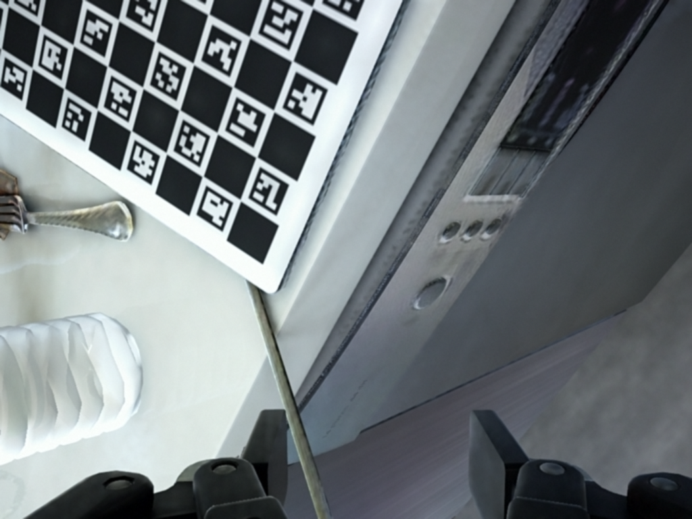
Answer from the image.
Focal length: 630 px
Question: Could you check if the long thin rod at (301,451) is closer to the camera than 60 cm? Reply YES or NO.
Answer: YES.

Question: Could you check if the metal fork at (109,219) is closer to the camera than 50 cm? Reply YES or NO.
Answer: YES.

Question: Could you check if the surface at (239,445) is closer to the camera than 80 cm? Reply YES or NO.
Answer: YES.

Question: Could you check if the surface at (146,90) is closer to the camera than 10 cm? Reply YES or NO.
Answer: NO.

Question: Could you check if the surface at (640,351) is closer to the camera than 200 cm? Reply YES or NO.
Answer: YES.

Question: Could you check if the surface at (546,315) is closer to the camera than 100 cm? Reply YES or NO.
Answer: YES.

